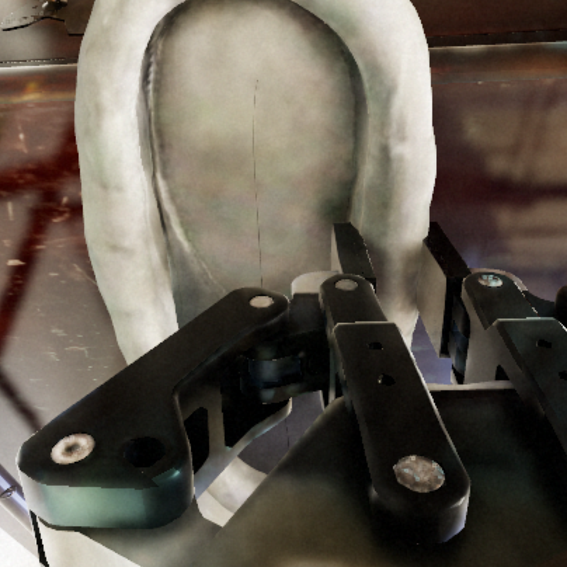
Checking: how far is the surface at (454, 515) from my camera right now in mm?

69

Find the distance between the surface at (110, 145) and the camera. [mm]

137

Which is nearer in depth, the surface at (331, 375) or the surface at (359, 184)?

surface at (331, 375)

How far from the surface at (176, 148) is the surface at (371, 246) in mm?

56

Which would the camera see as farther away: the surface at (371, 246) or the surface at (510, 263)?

surface at (510, 263)

